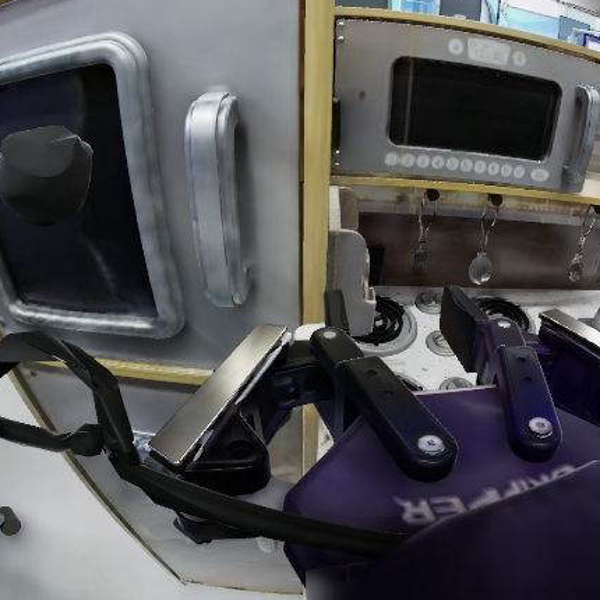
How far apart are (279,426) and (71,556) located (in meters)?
1.017

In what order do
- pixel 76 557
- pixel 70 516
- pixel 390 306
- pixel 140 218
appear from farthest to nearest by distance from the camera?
pixel 70 516 → pixel 76 557 → pixel 390 306 → pixel 140 218

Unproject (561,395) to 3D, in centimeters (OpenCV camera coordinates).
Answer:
(8.8, 3.4, 11.3)

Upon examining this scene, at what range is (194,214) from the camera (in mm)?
164

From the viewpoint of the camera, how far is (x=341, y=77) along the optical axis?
34.6cm

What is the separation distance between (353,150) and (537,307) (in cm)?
45.6

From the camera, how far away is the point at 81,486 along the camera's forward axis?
2.952 ft

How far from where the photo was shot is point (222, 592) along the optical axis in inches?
28.19

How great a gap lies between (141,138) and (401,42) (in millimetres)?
287

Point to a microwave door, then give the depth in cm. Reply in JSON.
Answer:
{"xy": [436, 131], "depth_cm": 37.8}

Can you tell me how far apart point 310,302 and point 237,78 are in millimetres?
122

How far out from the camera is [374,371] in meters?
0.097

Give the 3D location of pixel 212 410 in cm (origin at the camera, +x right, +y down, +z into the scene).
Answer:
(-1.9, 2.5, 8.5)

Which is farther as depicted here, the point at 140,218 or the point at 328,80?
the point at 140,218

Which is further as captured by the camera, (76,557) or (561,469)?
(76,557)

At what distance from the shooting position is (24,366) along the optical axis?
0.956ft

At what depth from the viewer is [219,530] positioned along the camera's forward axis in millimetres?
81

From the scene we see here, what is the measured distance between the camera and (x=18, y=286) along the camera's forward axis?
23.4 cm
